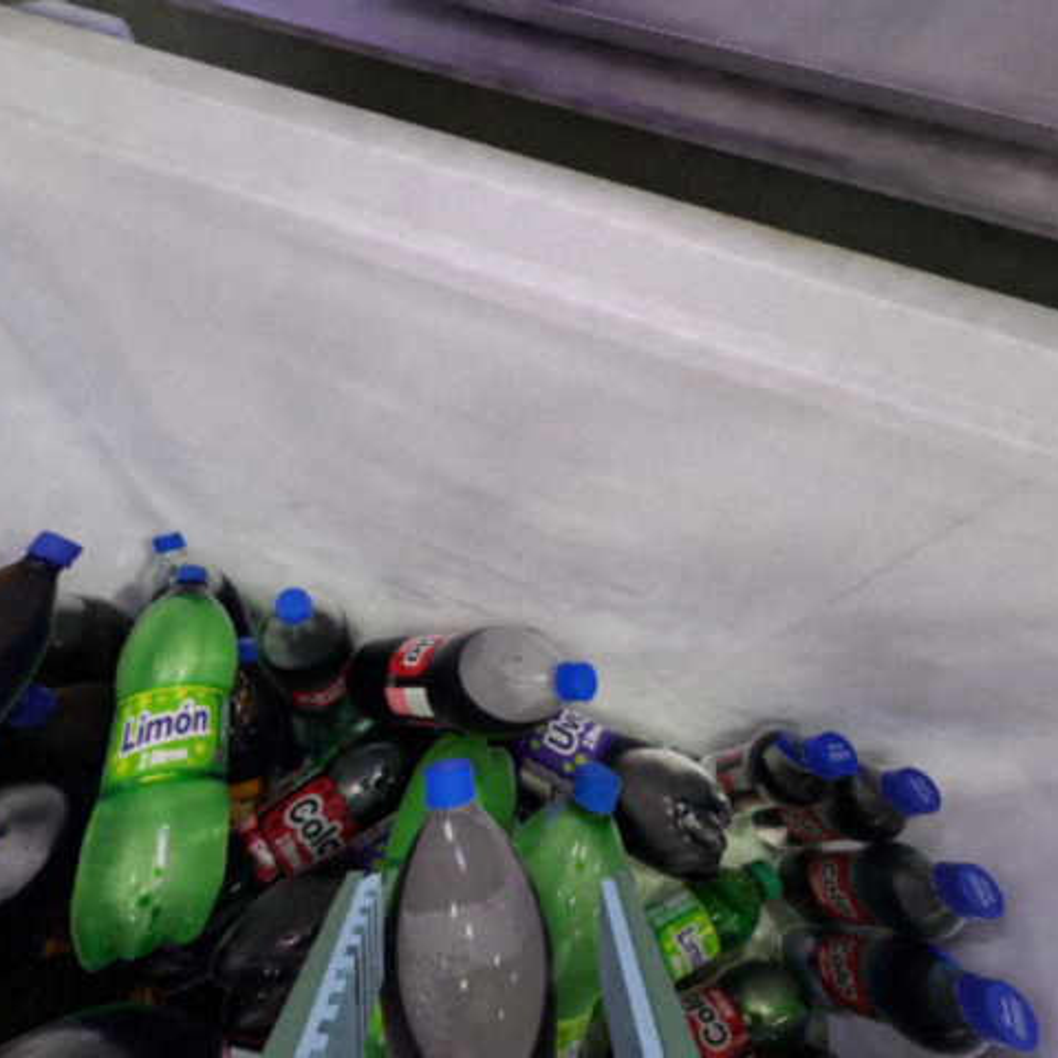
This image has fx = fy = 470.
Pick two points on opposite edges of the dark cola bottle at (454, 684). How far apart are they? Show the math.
True span ~ 8.1 cm
Edge pixels: (454, 634), (454, 729)
Span in pixels = 729 - 634 = 95 px
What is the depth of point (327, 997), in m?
0.076
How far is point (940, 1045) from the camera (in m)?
0.291
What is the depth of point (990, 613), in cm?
23.3
